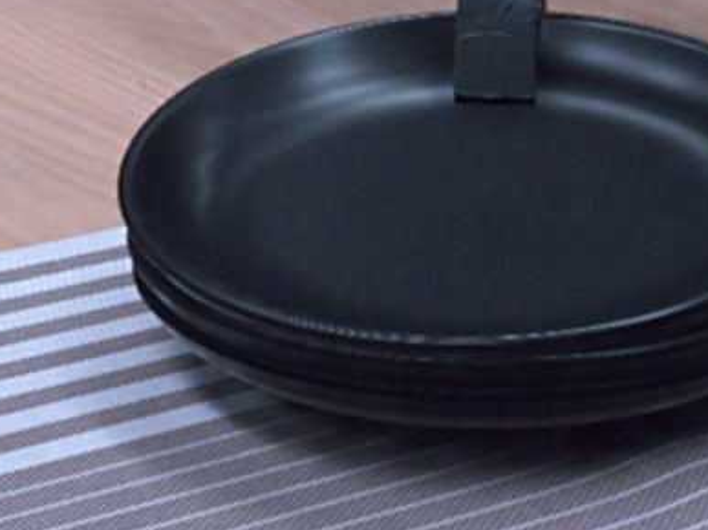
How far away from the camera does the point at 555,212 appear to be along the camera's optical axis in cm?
81.4

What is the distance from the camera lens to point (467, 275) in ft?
2.57

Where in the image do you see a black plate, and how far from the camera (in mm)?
[372, 187], 833 mm

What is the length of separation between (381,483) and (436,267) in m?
0.07

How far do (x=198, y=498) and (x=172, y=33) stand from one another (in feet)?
1.43

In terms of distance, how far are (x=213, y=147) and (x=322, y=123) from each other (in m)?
0.04

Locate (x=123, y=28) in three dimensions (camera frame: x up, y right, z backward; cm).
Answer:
(9.8, -9.5, -114.9)

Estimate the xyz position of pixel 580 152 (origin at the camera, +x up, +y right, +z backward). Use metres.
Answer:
(0.035, 0.070, -0.847)

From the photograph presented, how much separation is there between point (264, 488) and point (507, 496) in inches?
2.56

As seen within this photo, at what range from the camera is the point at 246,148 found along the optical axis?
852mm

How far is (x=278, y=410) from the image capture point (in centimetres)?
78.8

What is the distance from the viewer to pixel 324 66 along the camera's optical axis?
34.81 inches

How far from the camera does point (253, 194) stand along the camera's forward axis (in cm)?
83.1

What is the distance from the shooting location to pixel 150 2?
118.4 centimetres

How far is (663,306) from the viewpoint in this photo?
0.76m
